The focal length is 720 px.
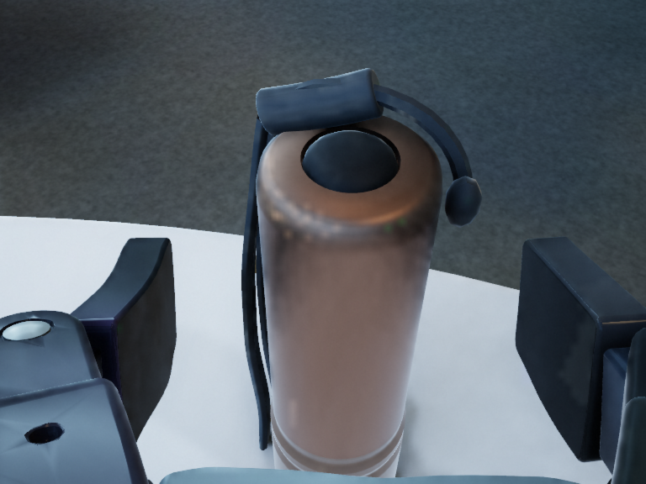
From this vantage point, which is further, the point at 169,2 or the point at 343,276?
the point at 169,2

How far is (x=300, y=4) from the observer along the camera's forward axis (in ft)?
5.532

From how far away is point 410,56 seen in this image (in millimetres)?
1549

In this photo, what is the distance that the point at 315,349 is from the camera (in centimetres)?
10.5

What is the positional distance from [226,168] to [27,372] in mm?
1256

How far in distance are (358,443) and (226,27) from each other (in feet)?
5.240

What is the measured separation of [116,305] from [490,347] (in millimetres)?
115

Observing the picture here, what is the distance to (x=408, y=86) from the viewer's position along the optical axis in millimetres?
1479

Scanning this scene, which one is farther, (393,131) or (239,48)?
(239,48)

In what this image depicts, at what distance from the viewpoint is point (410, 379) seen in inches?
6.95

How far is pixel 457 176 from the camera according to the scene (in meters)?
0.099

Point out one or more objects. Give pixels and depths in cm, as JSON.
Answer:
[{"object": "flashlight", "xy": [324, 174], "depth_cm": 9.0}]

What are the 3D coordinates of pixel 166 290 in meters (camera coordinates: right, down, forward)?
(-0.025, 0.008, 0.116)

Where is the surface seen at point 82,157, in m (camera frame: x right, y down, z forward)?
(-0.444, -0.156, 1.323)

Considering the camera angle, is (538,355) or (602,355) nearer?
(602,355)

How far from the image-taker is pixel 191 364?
0.587ft

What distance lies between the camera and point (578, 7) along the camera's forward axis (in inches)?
66.57

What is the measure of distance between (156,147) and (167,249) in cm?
127.1
